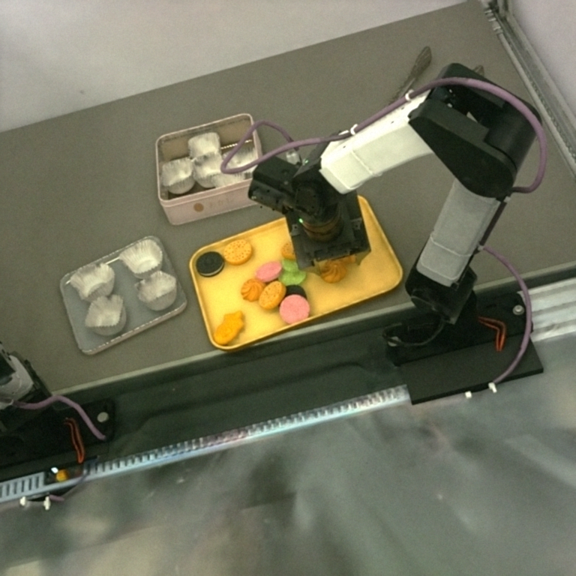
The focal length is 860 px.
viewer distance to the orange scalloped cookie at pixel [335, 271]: 131 centimetres
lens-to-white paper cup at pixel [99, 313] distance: 137 centimetres
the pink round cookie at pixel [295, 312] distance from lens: 128 centimetres
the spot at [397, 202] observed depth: 140 centimetres
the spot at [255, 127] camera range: 117 centimetres
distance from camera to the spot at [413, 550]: 103 centimetres
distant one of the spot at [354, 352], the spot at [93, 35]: the spot at [93, 35]
